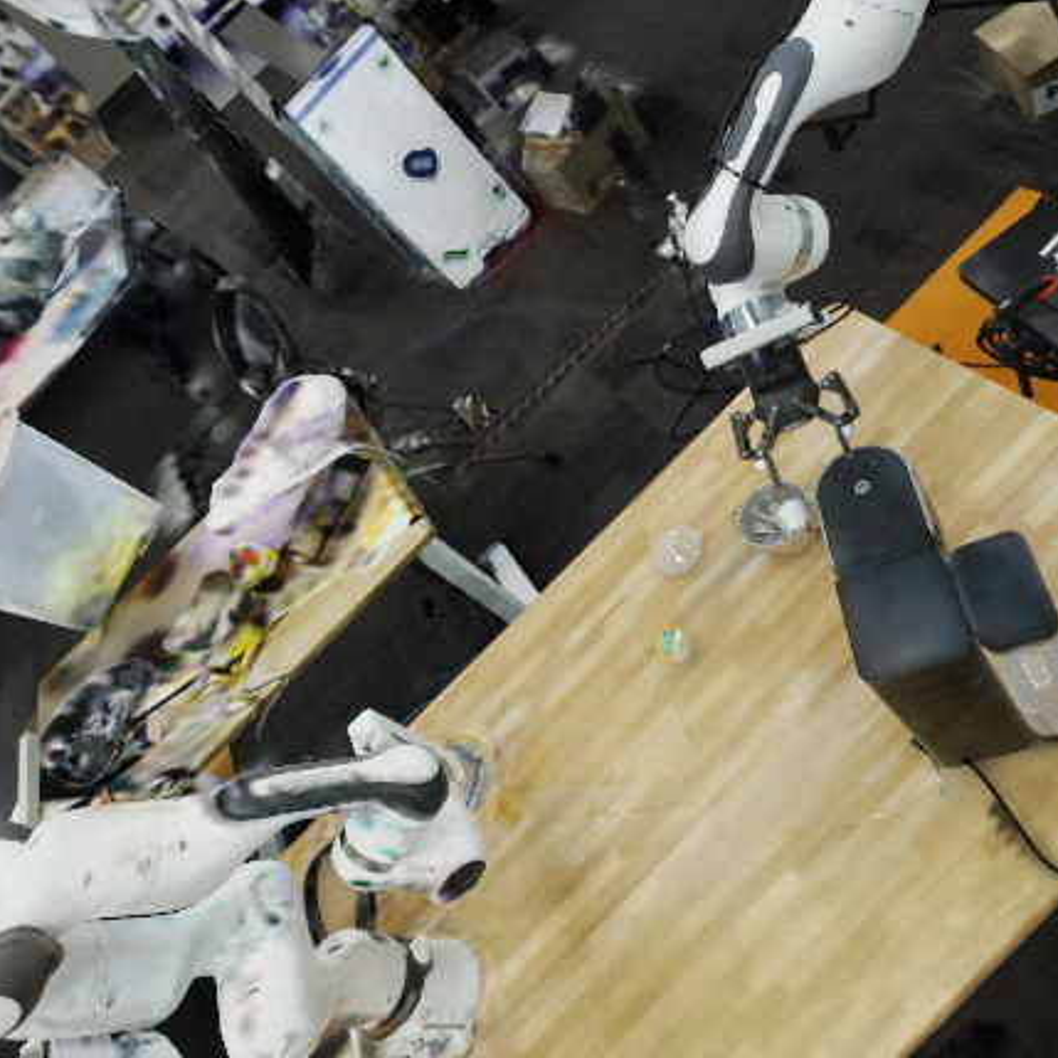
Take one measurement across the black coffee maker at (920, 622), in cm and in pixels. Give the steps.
Actual size ≈ 40.2 cm
Opposite edges: (816, 484), (1019, 752)
Apparent size = √((1019 - 816)² + (752 - 484)²) = 336 px
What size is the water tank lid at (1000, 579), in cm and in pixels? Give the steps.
Actual size ≈ 12.0 cm
Opposite edges: (985, 537), (1024, 645)
Apparent size = √((1024 - 985)² + (645 - 537)²) = 115 px
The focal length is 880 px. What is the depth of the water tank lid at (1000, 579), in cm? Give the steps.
Distance from the camera = focal length × actual size / apparent size = 880 × 12.0 / 115 = 91.8 cm
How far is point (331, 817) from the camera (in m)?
1.617
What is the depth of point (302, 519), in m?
2.050
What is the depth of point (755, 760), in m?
1.251
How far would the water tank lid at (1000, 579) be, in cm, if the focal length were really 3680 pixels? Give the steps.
Distance from the camera = focal length × actual size / apparent size = 3680 × 12.0 / 115 = 384.0 cm
